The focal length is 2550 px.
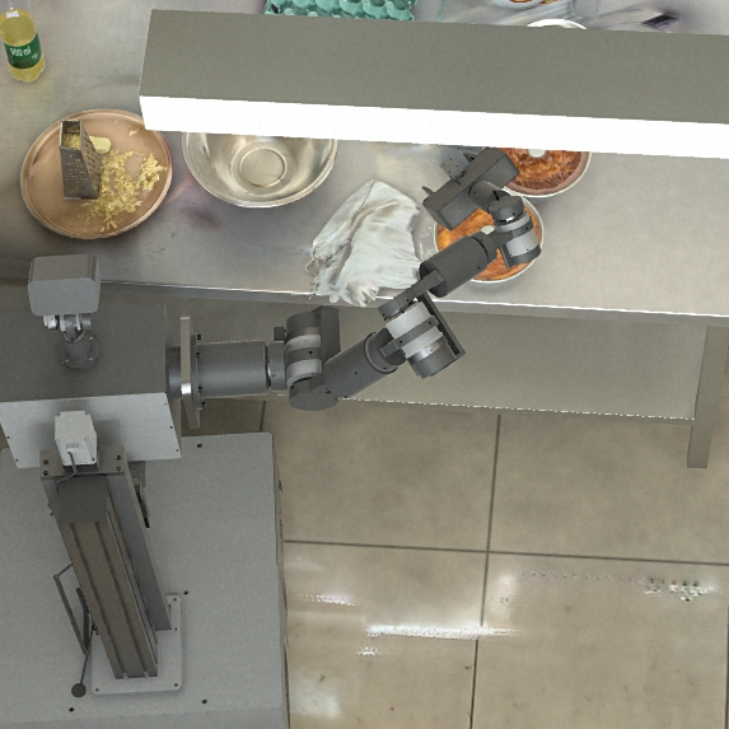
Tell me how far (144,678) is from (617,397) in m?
1.124

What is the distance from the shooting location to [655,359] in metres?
5.196

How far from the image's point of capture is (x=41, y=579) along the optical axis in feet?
16.094

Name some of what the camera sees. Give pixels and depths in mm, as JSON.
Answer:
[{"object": "white cloth", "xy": [377, 241], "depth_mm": 4591}]

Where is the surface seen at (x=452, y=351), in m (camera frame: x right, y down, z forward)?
(0.140, -0.020, 4.075)

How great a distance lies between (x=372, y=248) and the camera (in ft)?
15.033

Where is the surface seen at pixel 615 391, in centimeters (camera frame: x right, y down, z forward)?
(50.6, 5.4, 516.7)

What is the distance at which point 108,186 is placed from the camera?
4710 millimetres

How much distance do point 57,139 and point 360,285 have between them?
2.171ft

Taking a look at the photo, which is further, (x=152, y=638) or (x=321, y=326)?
(x=152, y=638)

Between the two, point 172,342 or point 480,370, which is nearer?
point 172,342

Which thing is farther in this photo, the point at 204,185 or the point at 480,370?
the point at 480,370

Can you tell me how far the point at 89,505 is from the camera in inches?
163.86

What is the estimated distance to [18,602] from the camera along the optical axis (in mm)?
4886

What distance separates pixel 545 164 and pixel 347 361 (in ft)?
2.200

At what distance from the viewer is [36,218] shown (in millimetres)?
4668

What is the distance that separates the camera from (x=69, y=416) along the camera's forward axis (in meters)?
4.101

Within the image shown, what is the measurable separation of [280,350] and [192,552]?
2.498 ft
